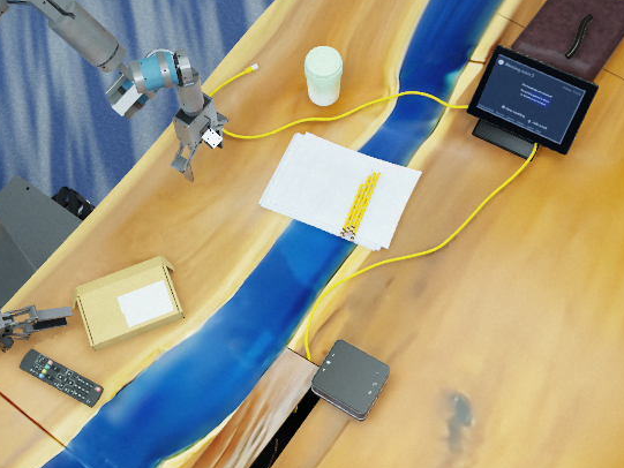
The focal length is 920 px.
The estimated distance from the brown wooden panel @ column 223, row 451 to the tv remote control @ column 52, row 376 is 0.40 meters.
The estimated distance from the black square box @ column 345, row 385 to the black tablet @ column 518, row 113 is 0.76 meters.
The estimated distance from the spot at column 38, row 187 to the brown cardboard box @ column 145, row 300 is 1.15 meters.
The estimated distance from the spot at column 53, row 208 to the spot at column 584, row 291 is 1.45 meters.
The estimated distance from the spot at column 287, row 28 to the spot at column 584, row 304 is 1.01 meters.
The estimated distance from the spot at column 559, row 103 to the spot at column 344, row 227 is 0.57 meters.
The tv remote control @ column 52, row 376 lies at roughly 1.96 meters from the camera.
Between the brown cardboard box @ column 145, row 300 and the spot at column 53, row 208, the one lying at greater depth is the spot at column 53, row 208.
